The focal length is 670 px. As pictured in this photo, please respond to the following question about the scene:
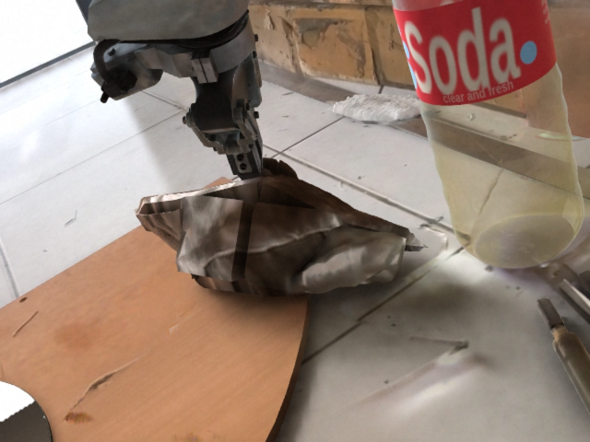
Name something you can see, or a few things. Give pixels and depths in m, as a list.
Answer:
- crumpled brown cloth (284, 212): 0.471 m
- white scrap (401, 108): 0.700 m
- clear bottle (487, 58): 0.361 m

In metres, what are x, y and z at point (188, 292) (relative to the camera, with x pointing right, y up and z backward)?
(-0.086, -0.058, -0.536)

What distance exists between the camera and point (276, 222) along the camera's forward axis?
46.8cm

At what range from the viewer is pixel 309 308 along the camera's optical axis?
0.47 metres

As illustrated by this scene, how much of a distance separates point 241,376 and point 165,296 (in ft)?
0.46

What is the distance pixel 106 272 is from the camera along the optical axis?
614 mm

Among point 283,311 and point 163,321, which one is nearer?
point 283,311

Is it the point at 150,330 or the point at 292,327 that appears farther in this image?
the point at 150,330

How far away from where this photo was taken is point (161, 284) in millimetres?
562

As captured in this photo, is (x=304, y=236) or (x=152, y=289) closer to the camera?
(x=304, y=236)

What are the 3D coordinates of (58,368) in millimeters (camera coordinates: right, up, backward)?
(-180, -112, -505)

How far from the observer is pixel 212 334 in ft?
1.56

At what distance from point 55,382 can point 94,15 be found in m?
0.27

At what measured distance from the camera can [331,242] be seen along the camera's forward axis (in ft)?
1.54

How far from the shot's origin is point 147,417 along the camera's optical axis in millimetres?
424

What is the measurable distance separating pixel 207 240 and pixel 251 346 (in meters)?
0.09

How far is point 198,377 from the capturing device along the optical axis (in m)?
0.44

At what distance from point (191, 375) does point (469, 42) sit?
0.894 feet
